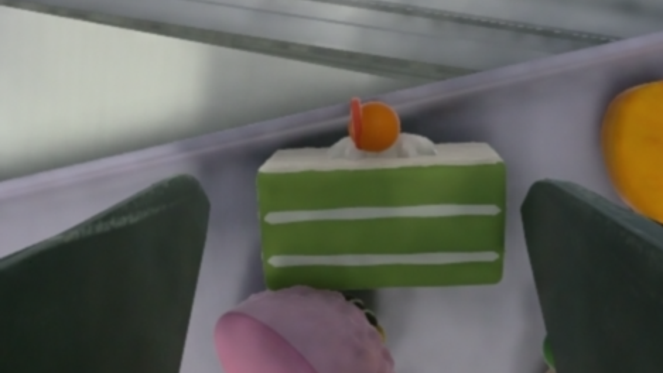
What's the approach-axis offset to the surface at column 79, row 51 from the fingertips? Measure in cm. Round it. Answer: Around 5 cm to go.
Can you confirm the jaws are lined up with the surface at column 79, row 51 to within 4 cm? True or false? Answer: False.
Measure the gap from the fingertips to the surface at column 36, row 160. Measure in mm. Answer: Estimated at 111 mm.
